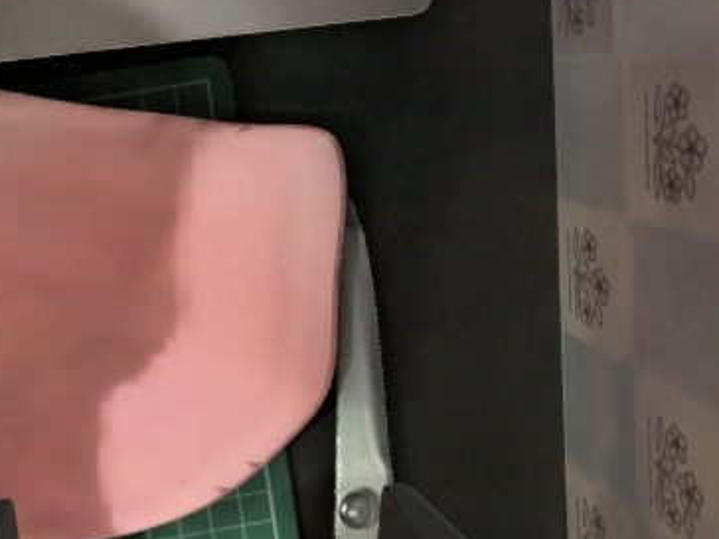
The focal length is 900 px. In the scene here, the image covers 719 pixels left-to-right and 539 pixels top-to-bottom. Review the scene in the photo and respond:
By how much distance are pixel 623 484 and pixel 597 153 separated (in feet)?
0.31

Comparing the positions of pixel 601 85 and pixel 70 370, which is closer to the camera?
pixel 70 370

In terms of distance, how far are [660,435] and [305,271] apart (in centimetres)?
10.3

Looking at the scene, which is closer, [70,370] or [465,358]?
[70,370]

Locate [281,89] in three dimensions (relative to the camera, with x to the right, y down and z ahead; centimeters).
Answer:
(-2.4, -5.4, 26.9)

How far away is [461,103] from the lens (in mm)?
282

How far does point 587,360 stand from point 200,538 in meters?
0.13

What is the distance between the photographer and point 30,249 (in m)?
0.23

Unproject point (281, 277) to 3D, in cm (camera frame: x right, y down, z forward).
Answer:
(-2.3, 0.2, 25.9)

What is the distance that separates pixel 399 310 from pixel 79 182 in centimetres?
11.0

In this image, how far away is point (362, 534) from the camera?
294mm

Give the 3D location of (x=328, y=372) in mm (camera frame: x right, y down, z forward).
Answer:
(-10, 31, 275)

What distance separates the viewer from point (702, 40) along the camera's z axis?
0.723 ft

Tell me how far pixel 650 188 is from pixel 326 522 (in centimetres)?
14.5

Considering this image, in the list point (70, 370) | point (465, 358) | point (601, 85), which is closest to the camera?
point (70, 370)

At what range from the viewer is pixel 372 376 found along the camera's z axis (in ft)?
0.94

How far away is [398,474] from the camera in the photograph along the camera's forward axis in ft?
0.99

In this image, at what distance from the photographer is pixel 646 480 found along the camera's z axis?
26.7 cm

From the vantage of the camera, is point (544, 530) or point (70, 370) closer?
point (70, 370)

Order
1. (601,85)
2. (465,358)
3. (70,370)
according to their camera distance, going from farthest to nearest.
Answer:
(465,358)
(601,85)
(70,370)

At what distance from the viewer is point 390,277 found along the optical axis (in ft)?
0.95

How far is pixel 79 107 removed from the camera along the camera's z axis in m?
0.24

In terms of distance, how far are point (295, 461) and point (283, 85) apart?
12.0cm
